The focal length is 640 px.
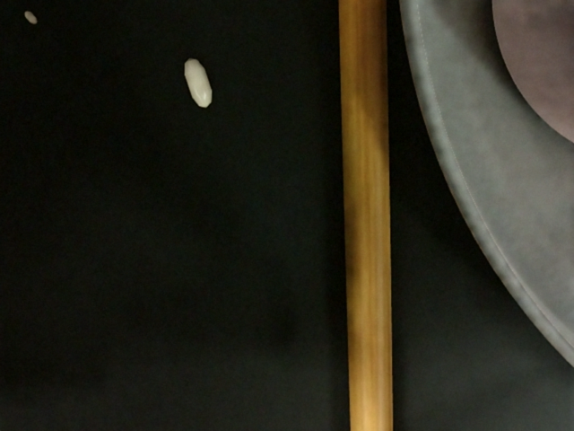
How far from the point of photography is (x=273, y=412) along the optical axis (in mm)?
117

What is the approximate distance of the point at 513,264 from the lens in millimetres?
109

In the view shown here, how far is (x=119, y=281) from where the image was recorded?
0.111m

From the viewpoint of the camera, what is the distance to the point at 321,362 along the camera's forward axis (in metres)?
0.117

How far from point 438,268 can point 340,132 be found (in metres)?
0.031

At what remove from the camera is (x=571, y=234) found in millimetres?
117

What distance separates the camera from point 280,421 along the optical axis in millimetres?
117

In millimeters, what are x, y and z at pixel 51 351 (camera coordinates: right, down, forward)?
(-41, 24, 111)

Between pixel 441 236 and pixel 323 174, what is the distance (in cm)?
2.5

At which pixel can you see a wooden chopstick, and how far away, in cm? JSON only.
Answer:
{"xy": [378, 409], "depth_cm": 11.1}

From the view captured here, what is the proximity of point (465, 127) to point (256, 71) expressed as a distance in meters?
0.038

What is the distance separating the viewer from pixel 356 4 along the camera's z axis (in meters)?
0.103

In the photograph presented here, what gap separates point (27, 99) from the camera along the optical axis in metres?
0.106

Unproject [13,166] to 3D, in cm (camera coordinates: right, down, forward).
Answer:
(-4.6, -0.8, 10.7)

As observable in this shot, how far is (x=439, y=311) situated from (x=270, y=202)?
1.47 inches
